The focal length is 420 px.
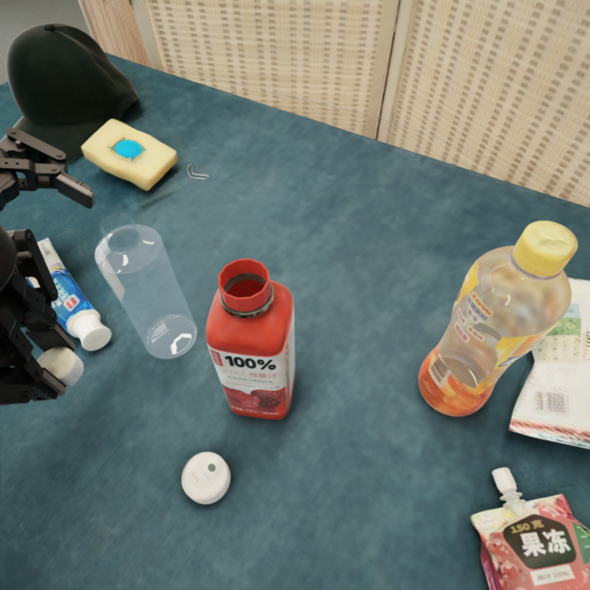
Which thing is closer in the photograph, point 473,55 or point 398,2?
point 473,55

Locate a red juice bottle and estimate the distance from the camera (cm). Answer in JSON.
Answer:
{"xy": [260, 390], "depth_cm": 34.9}

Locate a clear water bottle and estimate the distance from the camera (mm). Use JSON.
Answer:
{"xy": [141, 275], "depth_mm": 336}

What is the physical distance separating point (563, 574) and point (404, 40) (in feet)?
2.56

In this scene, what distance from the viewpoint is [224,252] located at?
1.752ft

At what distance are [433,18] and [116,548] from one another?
2.742ft

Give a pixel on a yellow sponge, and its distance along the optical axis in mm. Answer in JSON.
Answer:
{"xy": [152, 157], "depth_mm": 601}

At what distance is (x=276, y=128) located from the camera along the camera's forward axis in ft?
2.27

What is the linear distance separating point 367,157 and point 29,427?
55.7 cm

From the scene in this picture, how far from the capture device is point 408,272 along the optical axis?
50.9cm

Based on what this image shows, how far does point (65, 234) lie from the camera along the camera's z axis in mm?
558

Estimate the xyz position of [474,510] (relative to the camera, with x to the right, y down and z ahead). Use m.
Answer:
(0.154, 0.185, 0.357)

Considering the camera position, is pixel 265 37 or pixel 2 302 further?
pixel 265 37

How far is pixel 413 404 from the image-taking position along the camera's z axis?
1.354 feet

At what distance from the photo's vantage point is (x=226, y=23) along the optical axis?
768 millimetres

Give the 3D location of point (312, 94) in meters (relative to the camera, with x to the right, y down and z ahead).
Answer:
(0.036, -0.410, 0.852)

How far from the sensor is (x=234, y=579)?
332mm

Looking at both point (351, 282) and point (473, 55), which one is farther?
point (473, 55)

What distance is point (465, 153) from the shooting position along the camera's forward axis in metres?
0.76

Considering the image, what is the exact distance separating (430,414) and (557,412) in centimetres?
10.8
